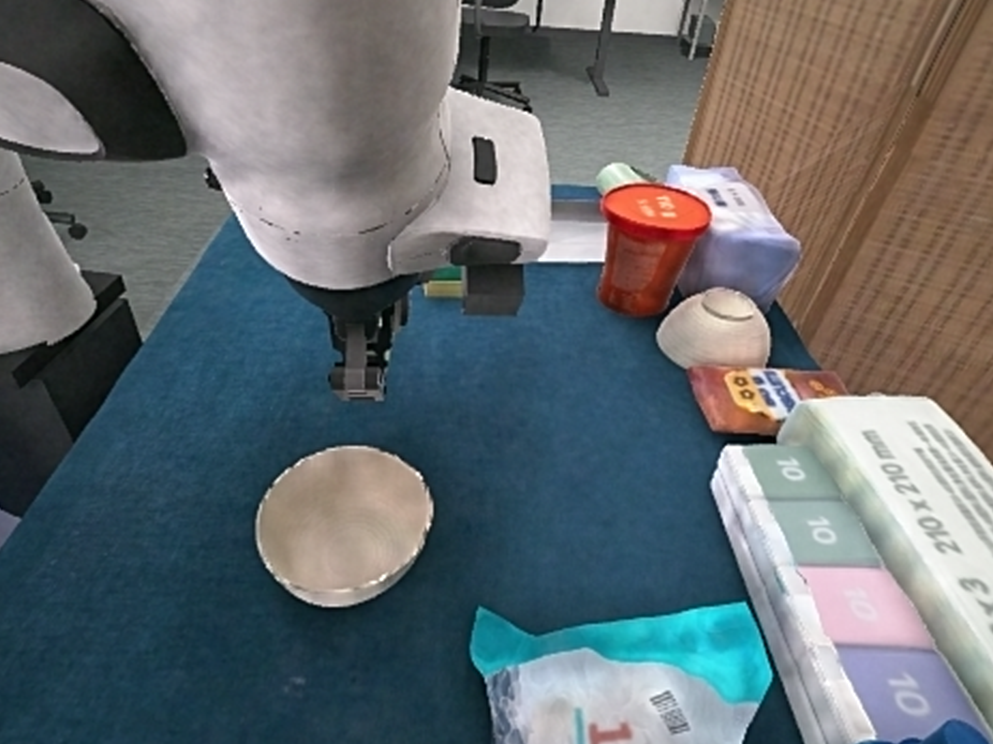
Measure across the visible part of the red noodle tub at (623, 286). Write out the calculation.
Actual span ~ 8.5 cm
Edges: (602, 265), (679, 278)
Span in pixels = sqrt((679 - 602)**2 + (278 - 265)**2) = 78 px
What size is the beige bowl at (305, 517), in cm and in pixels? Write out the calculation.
Actual span ~ 11.5 cm
Edges: (282, 585), (405, 462)
Span in pixels = sqrt((405 - 282)**2 + (585 - 462)**2) = 174 px
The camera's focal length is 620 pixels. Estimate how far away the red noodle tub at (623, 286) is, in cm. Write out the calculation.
Depth = focal length * actual span / span in pixels = 620 * 8.5 / 78 = 67.6 cm
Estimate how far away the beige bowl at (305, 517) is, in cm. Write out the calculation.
Depth = focal length * actual span / span in pixels = 620 * 11.5 / 174 = 41.0 cm
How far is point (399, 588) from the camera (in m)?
0.431
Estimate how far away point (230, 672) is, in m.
0.381
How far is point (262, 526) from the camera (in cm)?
40.8
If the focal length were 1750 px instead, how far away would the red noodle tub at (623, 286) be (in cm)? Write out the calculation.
Depth = focal length * actual span / span in pixels = 1750 * 8.5 / 78 = 190.7 cm
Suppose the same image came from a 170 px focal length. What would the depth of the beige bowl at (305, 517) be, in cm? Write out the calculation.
Depth = focal length * actual span / span in pixels = 170 * 11.5 / 174 = 11.2 cm
